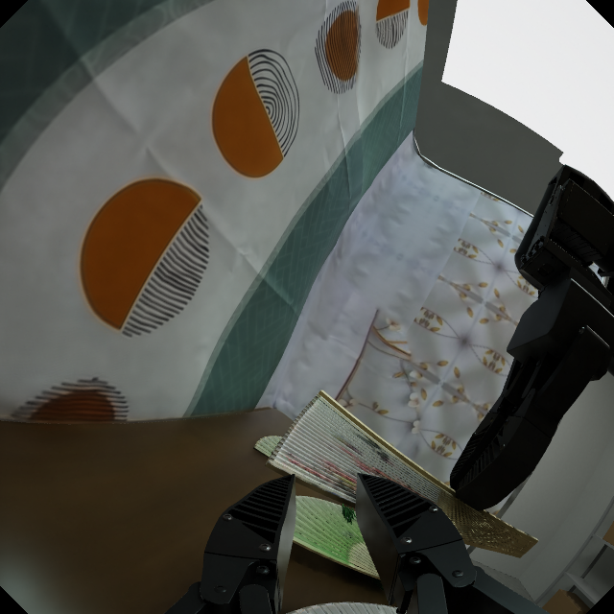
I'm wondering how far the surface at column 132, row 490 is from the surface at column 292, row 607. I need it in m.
0.172m

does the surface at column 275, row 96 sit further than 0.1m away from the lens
yes

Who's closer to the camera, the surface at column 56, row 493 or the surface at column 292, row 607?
the surface at column 56, row 493

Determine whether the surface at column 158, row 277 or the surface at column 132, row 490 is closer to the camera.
the surface at column 132, row 490

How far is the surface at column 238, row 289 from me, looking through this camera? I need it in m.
0.383m

